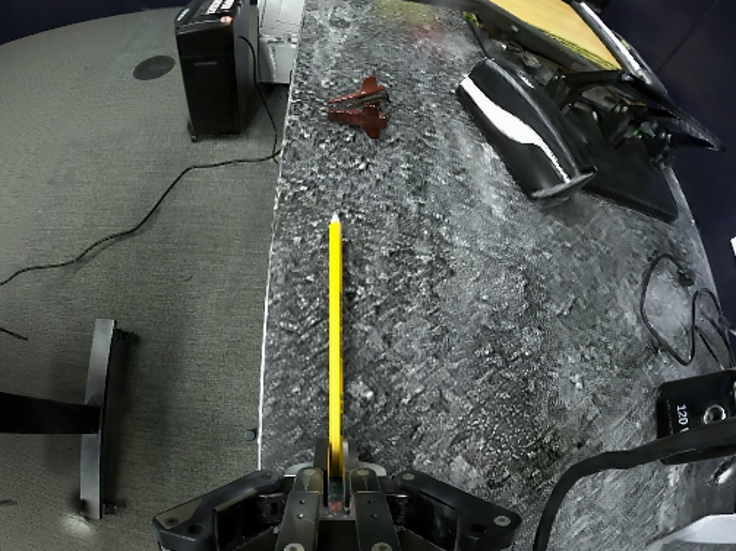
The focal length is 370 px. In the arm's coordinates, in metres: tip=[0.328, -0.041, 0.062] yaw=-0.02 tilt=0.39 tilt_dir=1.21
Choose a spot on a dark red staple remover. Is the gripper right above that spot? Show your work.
Dark red staple remover: pixel (373, 94)
Spot straight below the gripper: (331, 452)
Gap right in the picture ≈ 0.032 m
Gap up in the picture ≈ 0.284 m
Picture right, in the arm's axes = (cos(yaw), sin(yaw)) = (cos(-0.02), sin(-0.02)) = (1.000, -0.020)
Picture up, in the arm's axes = (-sin(yaw), cos(yaw)) = (0.020, 1.000)
Move = gap right * picture right + gap up * picture up = 0.032 * (1.000, -0.020) + 0.284 * (0.020, 1.000) = (0.038, 0.283) m
New position = tip + move = (0.328, -0.041) + (0.038, 0.283) = (0.366, 0.242) m
Length of the move = sqrt(0.038^2 + 0.283^2) = 0.286 m
Lined up (within 0.02 m)? 0.286 >= 0.02, so no
